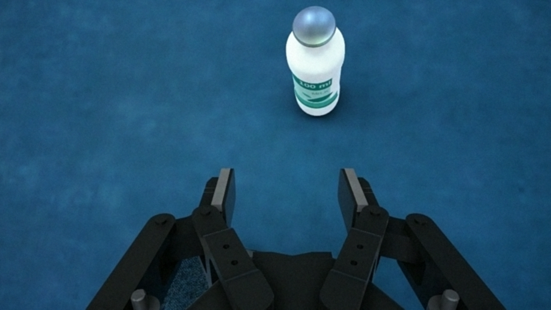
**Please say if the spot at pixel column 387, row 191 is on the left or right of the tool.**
Right

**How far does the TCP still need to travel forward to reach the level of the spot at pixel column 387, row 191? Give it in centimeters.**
Approximately 7.2 cm

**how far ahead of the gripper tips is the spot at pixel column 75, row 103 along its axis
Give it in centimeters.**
Approximately 15.9 cm

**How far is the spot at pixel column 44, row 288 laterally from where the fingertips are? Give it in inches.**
Left 8.4 in

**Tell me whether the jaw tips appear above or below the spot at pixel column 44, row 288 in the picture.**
Above

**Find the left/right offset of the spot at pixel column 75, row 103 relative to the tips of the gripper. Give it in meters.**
Left 0.204 m

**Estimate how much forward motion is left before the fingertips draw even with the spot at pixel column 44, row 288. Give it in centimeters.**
Approximately 5.1 cm

